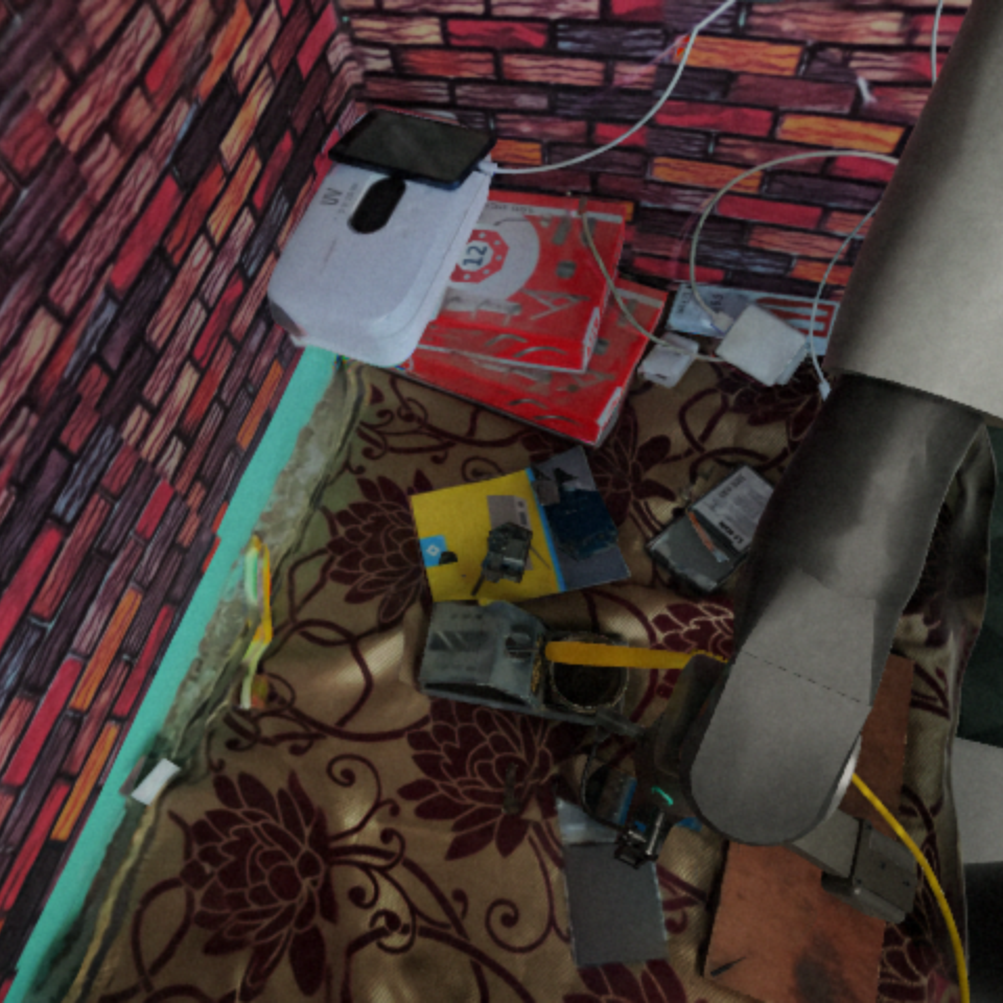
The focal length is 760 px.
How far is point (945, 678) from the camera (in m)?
0.64
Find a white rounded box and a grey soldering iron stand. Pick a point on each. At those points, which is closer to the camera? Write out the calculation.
White rounded box: at (377, 285), depth ~ 67.0 cm
Grey soldering iron stand: at (479, 671), depth ~ 60.8 cm
Comparison: 60.8 < 67.0
Closer: grey soldering iron stand
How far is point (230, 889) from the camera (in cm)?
61.1
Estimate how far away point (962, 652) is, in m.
0.71
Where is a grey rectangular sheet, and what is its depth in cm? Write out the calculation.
Pixel: (609, 930)
Edge pixels: (566, 908), (660, 896)
Size in the image = sqrt((660 - 566)**2 + (908 - 896)**2) = 95 px
True size ~ 7.2 cm
Depth = focal length * true size / size in the image = 760 * 7.2 / 95 = 57.6 cm
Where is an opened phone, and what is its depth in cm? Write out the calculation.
Pixel: (678, 554)
Edge pixels: (666, 532), (729, 574)
Size in the image = sqrt((729 - 666)**2 + (574 - 532)**2) = 76 px
True size ~ 6.5 cm
Depth = focal length * true size / size in the image = 760 * 6.5 / 76 = 65.0 cm
